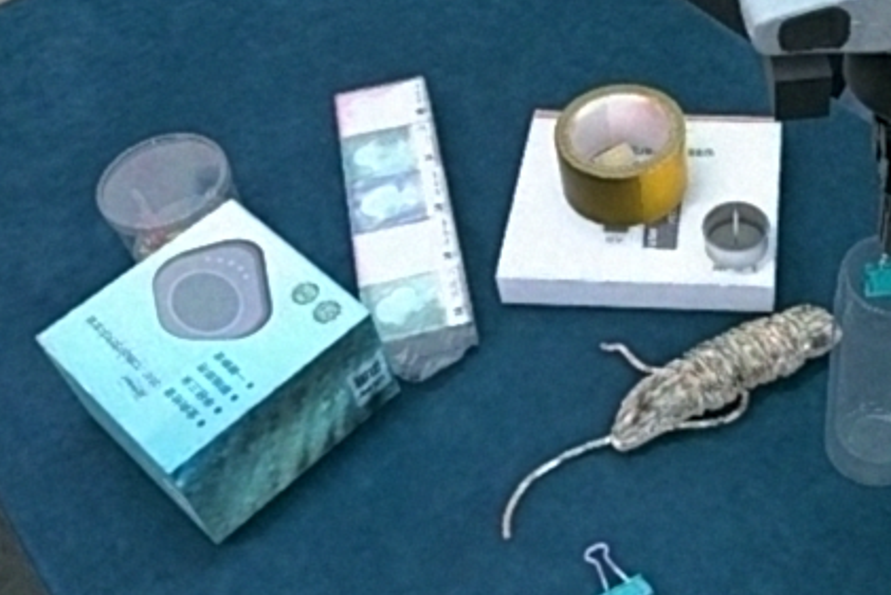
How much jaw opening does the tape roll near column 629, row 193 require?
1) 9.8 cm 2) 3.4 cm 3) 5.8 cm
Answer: 1
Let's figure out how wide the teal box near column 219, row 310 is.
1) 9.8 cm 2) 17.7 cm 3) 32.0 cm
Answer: 2
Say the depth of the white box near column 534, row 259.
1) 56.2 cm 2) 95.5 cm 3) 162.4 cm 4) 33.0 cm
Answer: 2
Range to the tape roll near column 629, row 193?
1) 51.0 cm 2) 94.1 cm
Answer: 2
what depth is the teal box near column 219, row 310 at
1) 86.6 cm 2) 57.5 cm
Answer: 1
